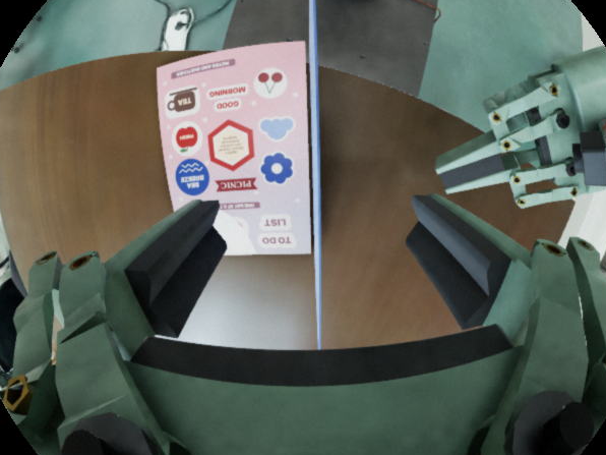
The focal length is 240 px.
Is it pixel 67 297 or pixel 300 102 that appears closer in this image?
pixel 67 297

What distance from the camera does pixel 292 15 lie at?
447mm

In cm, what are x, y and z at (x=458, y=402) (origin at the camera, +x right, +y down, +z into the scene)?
(1.6, 1.8, 1.6)

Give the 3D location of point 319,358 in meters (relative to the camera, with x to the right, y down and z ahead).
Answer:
(0.002, 0.015, 0.025)

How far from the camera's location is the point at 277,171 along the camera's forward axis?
0.225 m

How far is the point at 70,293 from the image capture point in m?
0.027

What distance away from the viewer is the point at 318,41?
1.567 feet

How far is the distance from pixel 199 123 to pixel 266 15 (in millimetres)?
502

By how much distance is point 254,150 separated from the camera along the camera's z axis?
0.217 meters

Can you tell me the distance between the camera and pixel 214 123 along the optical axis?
0.206 m

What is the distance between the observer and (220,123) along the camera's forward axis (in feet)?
0.675

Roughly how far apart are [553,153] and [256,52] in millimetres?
248

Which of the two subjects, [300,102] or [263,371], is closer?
[263,371]

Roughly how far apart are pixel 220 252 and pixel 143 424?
3.12 inches

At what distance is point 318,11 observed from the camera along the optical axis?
44.0cm

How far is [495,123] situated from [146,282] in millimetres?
178

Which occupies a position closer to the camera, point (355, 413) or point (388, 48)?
point (355, 413)
